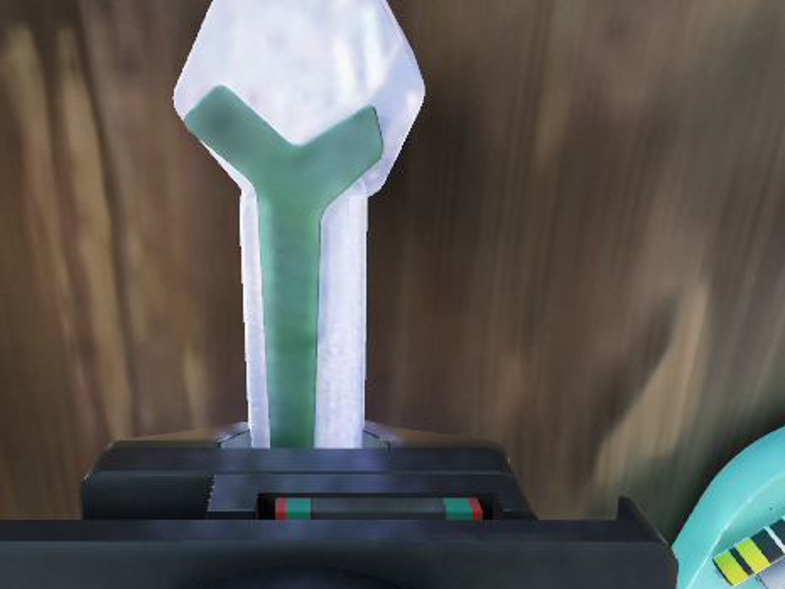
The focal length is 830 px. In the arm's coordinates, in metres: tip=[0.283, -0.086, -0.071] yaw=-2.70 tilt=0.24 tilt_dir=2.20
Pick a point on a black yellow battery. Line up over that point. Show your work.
Black yellow battery: at (774, 545)
Where the gripper would land: (303, 395)
Gap right in the picture: about 0.142 m
Gap up in the picture: about -0.051 m
Picture right, in the arm's axes = (cos(yaw), sin(yaw)) = (cos(-2.70), sin(-2.70)) = (-0.904, -0.427)
Picture up, in the arm's axes = (-sin(yaw), cos(yaw)) = (0.427, -0.904)
Move = gap right * picture right + gap up * picture up = 0.142 * (-0.904, -0.427) + (-0.051) * (0.427, -0.904) = (-0.150, -0.015) m
Goal = tip + move = (0.283, -0.086) + (-0.150, -0.015) = (0.133, -0.101) m
Length of the move = sqrt((-0.150)^2 + (-0.015)^2) = 0.151 m
Lined up before the move (within 0.02 m)? 0.151 >= 0.02, so no
